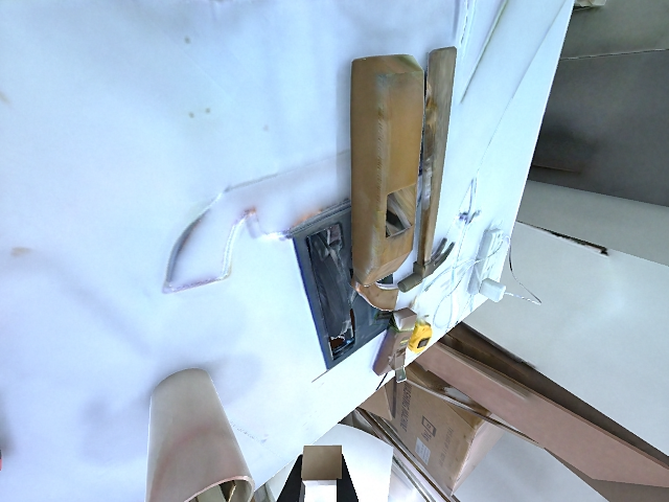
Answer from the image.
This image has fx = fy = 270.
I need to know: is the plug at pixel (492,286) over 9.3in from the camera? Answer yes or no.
Yes.
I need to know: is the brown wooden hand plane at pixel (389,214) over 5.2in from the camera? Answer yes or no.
Yes.
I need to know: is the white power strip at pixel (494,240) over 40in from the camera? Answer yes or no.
No.
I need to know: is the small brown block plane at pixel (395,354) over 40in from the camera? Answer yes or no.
No.
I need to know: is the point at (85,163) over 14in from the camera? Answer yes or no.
No.
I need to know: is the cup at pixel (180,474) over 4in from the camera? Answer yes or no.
Yes.
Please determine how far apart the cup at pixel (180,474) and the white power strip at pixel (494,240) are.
~22.7in.
